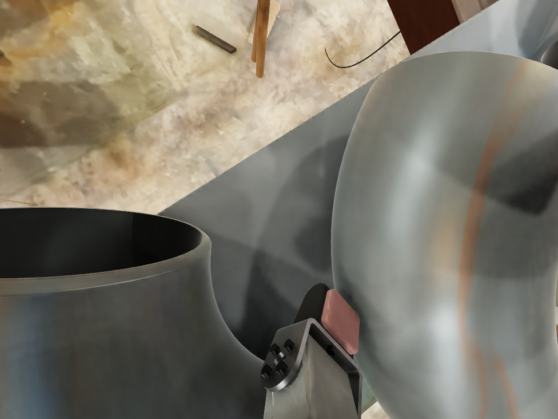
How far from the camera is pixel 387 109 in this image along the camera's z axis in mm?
109

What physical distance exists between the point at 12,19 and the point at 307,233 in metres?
1.78

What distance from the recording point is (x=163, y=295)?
82 mm

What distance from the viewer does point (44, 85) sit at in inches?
44.24

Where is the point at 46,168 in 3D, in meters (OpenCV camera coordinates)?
(-1.168, -0.209, 1.170)

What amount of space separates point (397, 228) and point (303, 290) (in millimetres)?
114

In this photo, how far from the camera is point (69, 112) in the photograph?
1.16 metres

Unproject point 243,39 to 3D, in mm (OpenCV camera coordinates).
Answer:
(-198, -952, 1261)

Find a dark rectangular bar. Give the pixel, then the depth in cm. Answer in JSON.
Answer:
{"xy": [212, 39], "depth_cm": 120.6}

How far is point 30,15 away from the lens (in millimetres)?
1078

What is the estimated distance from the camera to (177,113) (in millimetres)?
1246

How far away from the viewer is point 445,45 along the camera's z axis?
0.19 metres

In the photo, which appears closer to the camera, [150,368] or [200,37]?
[150,368]

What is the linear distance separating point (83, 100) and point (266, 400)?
1.58 m

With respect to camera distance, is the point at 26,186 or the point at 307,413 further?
the point at 26,186

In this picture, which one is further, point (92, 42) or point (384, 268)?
point (92, 42)

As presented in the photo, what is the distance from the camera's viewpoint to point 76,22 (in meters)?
1.11

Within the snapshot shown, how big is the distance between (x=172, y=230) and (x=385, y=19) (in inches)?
74.32
